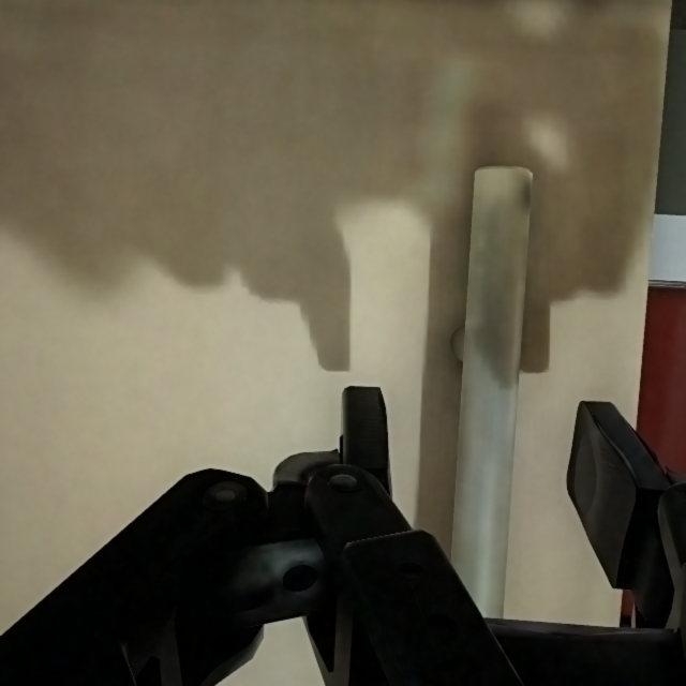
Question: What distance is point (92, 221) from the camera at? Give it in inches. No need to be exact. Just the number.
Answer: 7

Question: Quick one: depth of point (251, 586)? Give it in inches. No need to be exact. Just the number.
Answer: 5

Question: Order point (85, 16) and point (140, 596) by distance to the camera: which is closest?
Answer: point (140, 596)

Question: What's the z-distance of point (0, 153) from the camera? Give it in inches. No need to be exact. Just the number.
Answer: 7

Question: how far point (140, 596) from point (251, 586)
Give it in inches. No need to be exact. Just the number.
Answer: 1

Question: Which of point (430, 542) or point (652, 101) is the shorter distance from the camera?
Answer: point (430, 542)

